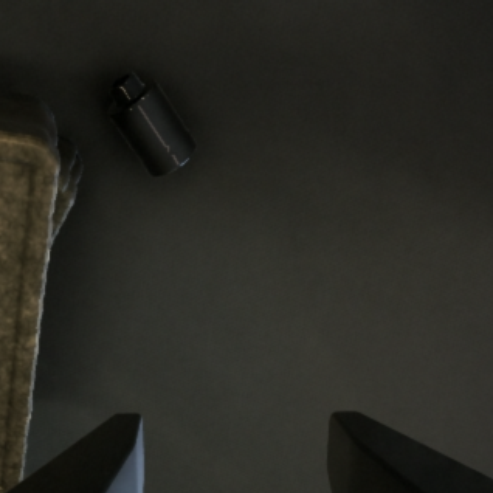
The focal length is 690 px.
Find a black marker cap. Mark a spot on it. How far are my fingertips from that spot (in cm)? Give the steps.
Where the fingertips would meet: pixel (235, 445), depth ≈ 10.8 cm
Black marker cap: pixel (152, 137), depth ≈ 20.8 cm
Ahead = object depth - fingertip depth = 20.8 - 10.8 = 10.0 cm
Right of the fingertips ≈ -1.5 cm
Down from the fingertips ≈ -7.3 cm
Distance = √(ahead² + right² + down²) = √(10.0² + (-1.5)² + (-7.3)²) = 12.5 cm
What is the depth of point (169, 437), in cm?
29.4
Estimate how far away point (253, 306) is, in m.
0.26
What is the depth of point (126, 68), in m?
0.21
